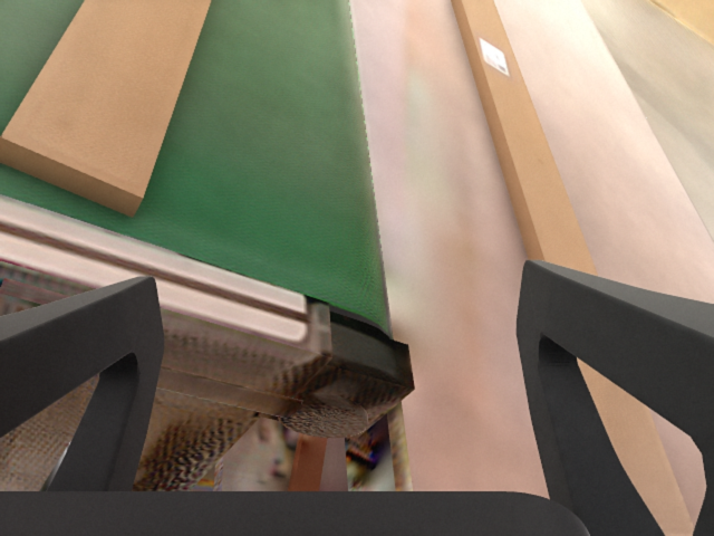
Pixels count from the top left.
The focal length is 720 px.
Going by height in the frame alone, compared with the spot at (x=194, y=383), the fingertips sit higher.
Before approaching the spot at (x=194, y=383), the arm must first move 9.5 cm to the left and 20.5 cm down.
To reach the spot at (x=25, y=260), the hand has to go left.
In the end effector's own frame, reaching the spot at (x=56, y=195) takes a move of 16.9 cm to the left, 9.7 cm down and 27.6 cm forward.
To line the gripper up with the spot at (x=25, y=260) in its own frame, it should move 16.5 cm to the left and 10.7 cm down.
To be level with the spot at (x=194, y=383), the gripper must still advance 24.1 cm.
